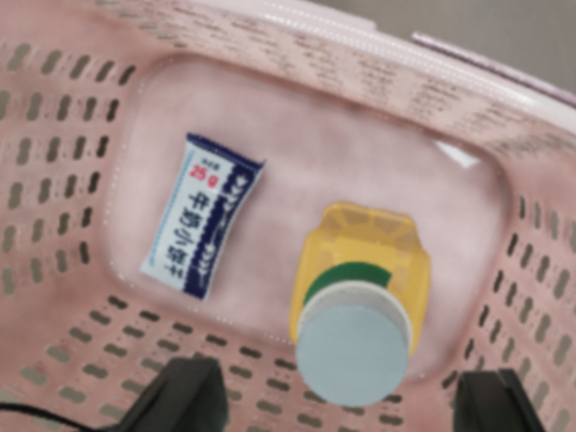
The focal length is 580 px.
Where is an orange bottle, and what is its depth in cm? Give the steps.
Position in the image: (355, 256)
Opposite edges: (297, 270), (428, 288)
Size in pixels = √((428 − 297)² + (288 − 270)²) = 132 px
Physical size ≈ 5.4 cm
Depth = focal length × physical size ÷ size in pixels = 580 × 5.4 ÷ 132 = 23.7 cm
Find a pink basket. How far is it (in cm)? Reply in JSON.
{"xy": [351, 138], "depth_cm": 32.7}
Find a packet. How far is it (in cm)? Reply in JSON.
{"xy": [218, 191], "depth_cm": 31.5}
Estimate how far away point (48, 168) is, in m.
0.264
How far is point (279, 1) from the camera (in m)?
0.152
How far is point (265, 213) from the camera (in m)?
0.339
